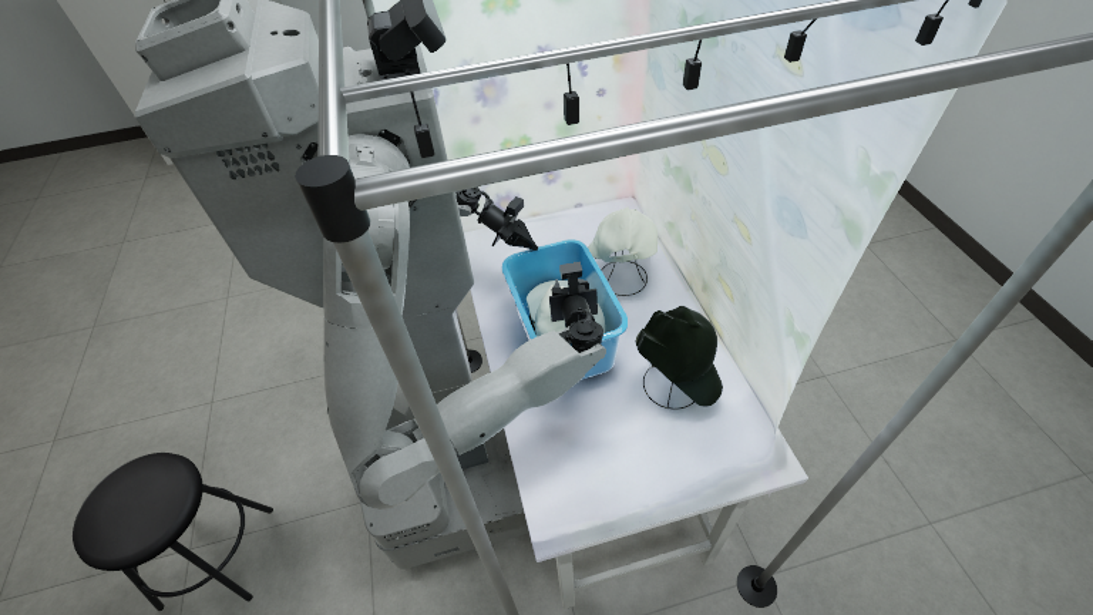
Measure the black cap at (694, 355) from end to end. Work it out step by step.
Real span ≈ 21.1 cm
Edge pixels: (651, 317), (720, 378)
Span in pixels = √((720 − 651)² + (378 − 317)²) = 92 px
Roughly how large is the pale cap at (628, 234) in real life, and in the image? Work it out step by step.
Real span ≈ 15.7 cm
Edge pixels: (594, 234), (657, 234)
Span in pixels = 657 − 594 = 63 px
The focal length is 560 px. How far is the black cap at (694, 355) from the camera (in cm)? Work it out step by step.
Distance from the camera = focal length × real span / span in pixels = 560 × 21.1 / 92 = 128.4 cm
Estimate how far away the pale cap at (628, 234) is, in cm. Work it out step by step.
Distance from the camera = focal length × real span / span in pixels = 560 × 15.7 / 63 = 139.6 cm
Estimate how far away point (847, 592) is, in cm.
170.5
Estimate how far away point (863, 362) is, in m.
2.24
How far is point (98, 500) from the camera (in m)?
1.54
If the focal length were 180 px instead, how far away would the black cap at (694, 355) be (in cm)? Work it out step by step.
Distance from the camera = focal length × real span / span in pixels = 180 × 21.1 / 92 = 41.3 cm
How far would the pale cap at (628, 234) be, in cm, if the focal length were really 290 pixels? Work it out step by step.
Distance from the camera = focal length × real span / span in pixels = 290 × 15.7 / 63 = 72.3 cm
